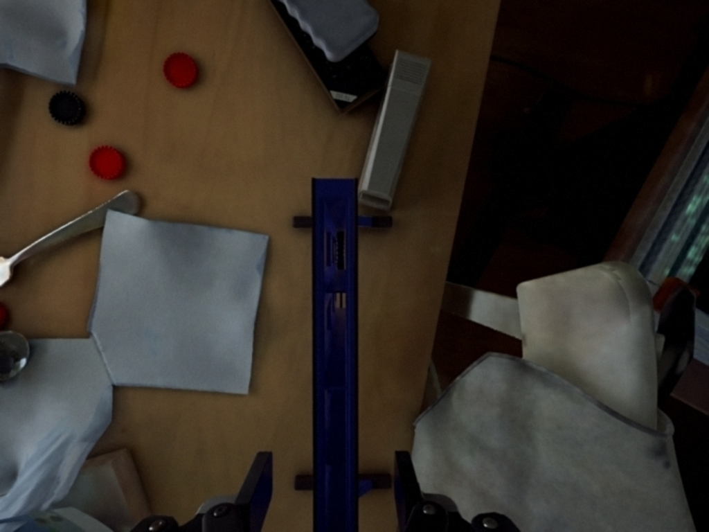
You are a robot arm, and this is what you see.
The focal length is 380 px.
Operator: Could you estimate how far the red disc @ column 184, row 73 is from the camera? Use a full sentence.
Robot: The depth of the red disc @ column 184, row 73 is 37 cm.
Operator: Is the napkin @ column 148, row 338 farther from the camera than the blue grid rack @ column 345, row 485, or is it the other way around? Use a full sentence.
Robot: When the napkin @ column 148, row 338 and the blue grid rack @ column 345, row 485 are compared by camera distance, the farther is the napkin.
Operator: is the camera less than 49 cm away from the spot at column 593, row 99
Return a boolean.
Robot: False
Operator: Camera distance of the spot at column 109, row 101? Use a full sentence.
Robot: Seen from the camera, the spot at column 109, row 101 lies at a depth of 37 cm.
Operator: depth from camera for the spot at column 438, row 461
Use a full sentence.
Robot: In this image, the depth of the spot at column 438, row 461 is roughly 35 cm.
Operator: i need the depth for the spot at column 198, row 23
Use a full sentence.
Robot: The distance between the lens and the spot at column 198, row 23 is 37 cm.
Operator: I want to know how far the spot at column 503, row 309 is from the camera. Use a full sentence.
Robot: The spot at column 503, row 309 has a depth from the camera of 35 cm.
